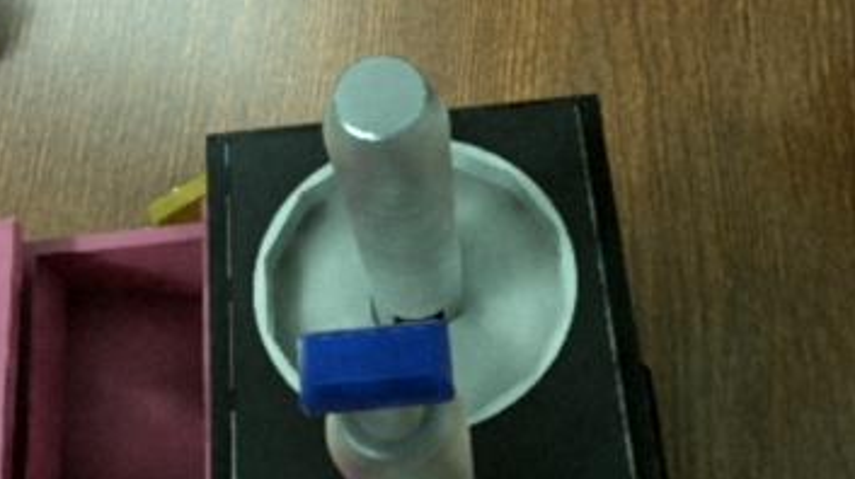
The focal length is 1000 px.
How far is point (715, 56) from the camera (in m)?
0.282
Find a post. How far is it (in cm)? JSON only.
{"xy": [412, 436], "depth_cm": 6.5}
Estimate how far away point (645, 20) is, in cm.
28.8
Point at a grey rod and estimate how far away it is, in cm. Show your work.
Position in the image: (417, 192)
Endpoints: (341, 195), (452, 186)
Size in pixels = √((452 - 341)² + (195 - 186)²) = 111 px
Physical size ≈ 1.1 cm
Distance = focal length × physical size / size in pixels = 1000 × 1.1 / 111 = 9.9 cm
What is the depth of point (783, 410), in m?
0.249
